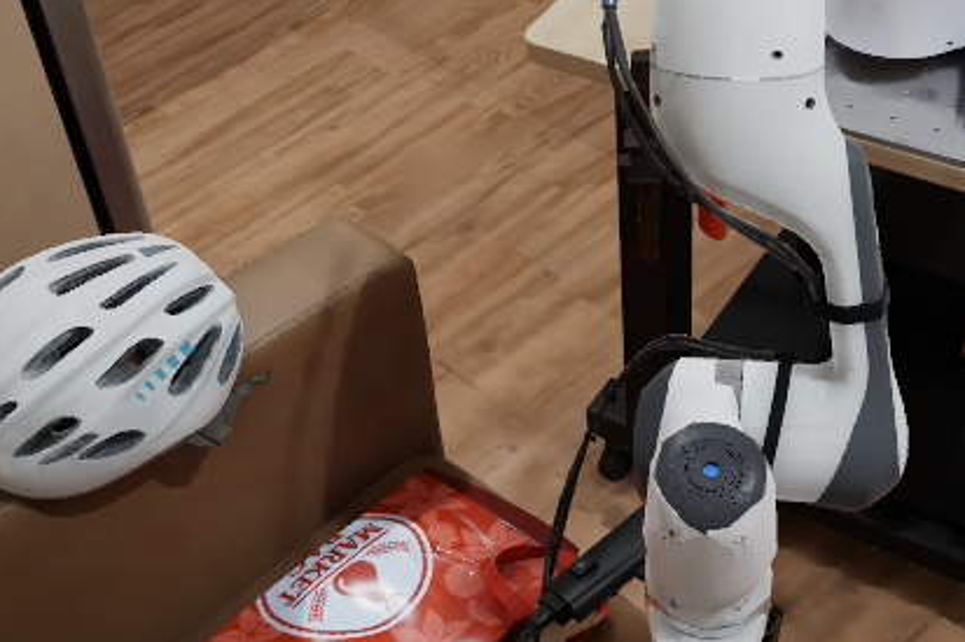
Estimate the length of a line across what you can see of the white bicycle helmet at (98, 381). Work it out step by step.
Real span ≈ 19.5 cm
Opposite edges: (51, 248), (131, 471)
Span in the image = √((131 − 51)² + (471 − 248)²) = 237 px
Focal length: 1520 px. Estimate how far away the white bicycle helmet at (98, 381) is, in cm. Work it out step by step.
Depth = focal length × real span / span in the image = 1520 × 19.5 / 237 = 125.1 cm
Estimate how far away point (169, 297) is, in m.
1.191
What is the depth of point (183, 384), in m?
1.192
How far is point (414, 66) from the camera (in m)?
2.813
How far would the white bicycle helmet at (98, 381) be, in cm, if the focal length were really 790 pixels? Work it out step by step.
Depth = focal length × real span / span in the image = 790 × 19.5 / 237 = 65.0 cm
